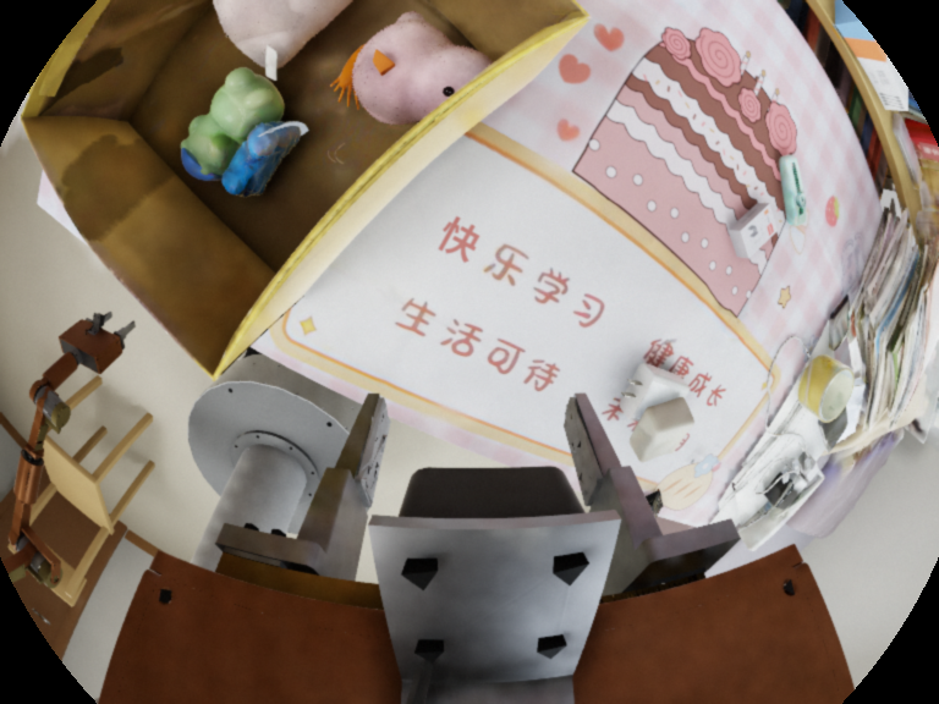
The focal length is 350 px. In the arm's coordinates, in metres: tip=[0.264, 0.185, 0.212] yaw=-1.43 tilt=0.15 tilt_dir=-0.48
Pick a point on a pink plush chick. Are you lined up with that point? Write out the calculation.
Pink plush chick: pixel (415, 86)
Where the gripper would land: (457, 306)
Offset right in the image ≈ -0.023 m
Offset up in the image ≈ 0.132 m
Image right, in the arm's axes = (cos(yaw), sin(yaw)) = (cos(-1.43), sin(-1.43)) = (0.140, -0.990)
Image up, in the arm's axes = (-sin(yaw), cos(yaw)) = (0.990, 0.140)
Move = offset right × image right + offset up × image up = -0.023 × (0.140, -0.990) + 0.132 × (0.990, 0.140) = (0.127, 0.041) m
Goal = tip + move = (0.264, 0.185) + (0.127, 0.041) = (0.391, 0.226) m
Length of the move = √(0.127² + 0.041²) = 0.133 m
Lined up (within 0.02 m)? 0.133 ≥ 0.02, so no
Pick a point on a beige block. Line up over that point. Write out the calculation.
Beige block: pixel (663, 425)
Where the gripper would land: (457, 306)
Offset right in the image ≈ 0.156 m
Offset up in the image ≈ -0.082 m
Image right, in the arm's axes = (cos(yaw), sin(yaw)) = (cos(-1.43), sin(-1.43)) = (0.140, -0.990)
Image up, in the arm's axes = (-sin(yaw), cos(yaw)) = (0.990, 0.140)
Move = offset right × image right + offset up × image up = 0.156 × (0.140, -0.990) + (-0.082) × (0.990, 0.140) = (-0.059, -0.166) m
Goal = tip + move = (0.264, 0.185) + (-0.059, -0.166) = (0.205, 0.019) m
Length of the move = √((-0.059)² + (-0.166)²) = 0.176 m
Lined up before moving (within 0.02 m)? 0.176 ≥ 0.02, so no
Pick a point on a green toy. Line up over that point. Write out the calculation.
Green toy: pixel (230, 105)
Where the gripper would land: (457, 306)
Offset right in the image ≈ -0.133 m
Offset up in the image ≈ 0.146 m
Image right, in the arm's axes = (cos(yaw), sin(yaw)) = (cos(-1.43), sin(-1.43)) = (0.140, -0.990)
Image up, in the arm's axes = (-sin(yaw), cos(yaw)) = (0.990, 0.140)
Move = offset right × image right + offset up × image up = -0.133 × (0.140, -0.990) + 0.146 × (0.990, 0.140) = (0.126, 0.152) m
Goal = tip + move = (0.264, 0.185) + (0.126, 0.152) = (0.390, 0.337) m
Length of the move = √(0.126² + 0.152²) = 0.197 m
Lined up before moving (within 0.02 m)? 0.197 ≥ 0.02, so no
